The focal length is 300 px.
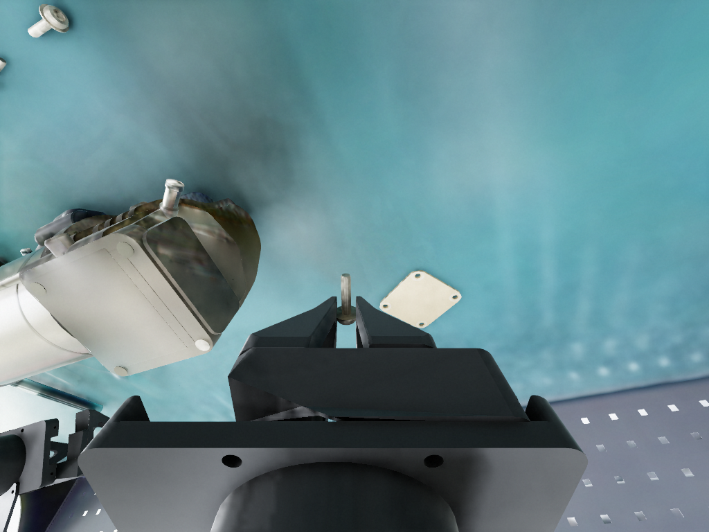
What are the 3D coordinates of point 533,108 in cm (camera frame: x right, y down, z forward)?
(12.9, -11.4, 21.9)

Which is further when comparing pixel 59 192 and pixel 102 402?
pixel 102 402

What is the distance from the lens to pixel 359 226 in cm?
28.1

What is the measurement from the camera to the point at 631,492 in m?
0.38

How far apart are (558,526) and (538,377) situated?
0.18m

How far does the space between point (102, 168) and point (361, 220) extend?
21.7 cm

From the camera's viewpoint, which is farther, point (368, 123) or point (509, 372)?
point (509, 372)

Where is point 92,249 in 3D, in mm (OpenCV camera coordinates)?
(-110, -7, 128)

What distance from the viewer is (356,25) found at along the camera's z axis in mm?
190

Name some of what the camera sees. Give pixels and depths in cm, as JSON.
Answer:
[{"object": "silver bolt", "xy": [345, 313], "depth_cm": 15.8}, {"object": "tan metal cover plate", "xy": [414, 294], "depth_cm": 33.0}]

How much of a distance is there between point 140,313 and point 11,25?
21.3 centimetres

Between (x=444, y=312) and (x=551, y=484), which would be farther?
(x=444, y=312)

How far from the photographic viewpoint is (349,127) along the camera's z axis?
0.23m

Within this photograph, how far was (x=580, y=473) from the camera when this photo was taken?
62 mm

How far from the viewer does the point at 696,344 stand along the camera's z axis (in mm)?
390

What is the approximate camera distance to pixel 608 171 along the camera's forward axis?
248mm

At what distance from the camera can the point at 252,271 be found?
225 mm

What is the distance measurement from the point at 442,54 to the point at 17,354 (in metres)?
0.32
